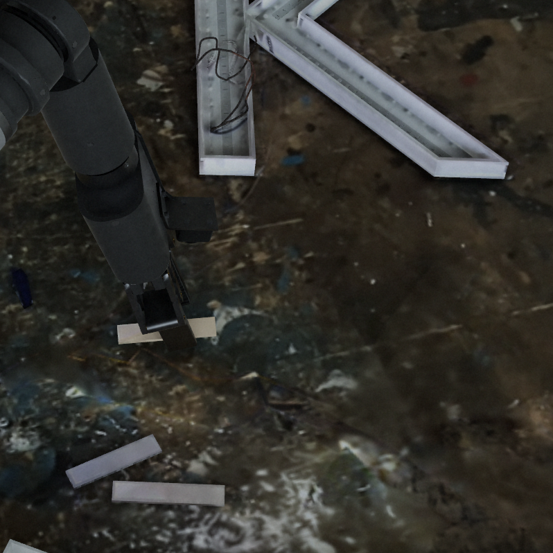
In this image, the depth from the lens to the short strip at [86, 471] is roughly 1.3 m.
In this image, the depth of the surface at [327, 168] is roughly 1.5 m.
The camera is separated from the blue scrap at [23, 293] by 1.4 m.
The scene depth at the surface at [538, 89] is 1.6 m.
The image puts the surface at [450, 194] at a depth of 1.5 m.
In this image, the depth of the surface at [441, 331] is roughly 1.4 m.
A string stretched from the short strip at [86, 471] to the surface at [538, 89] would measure 0.5 m.
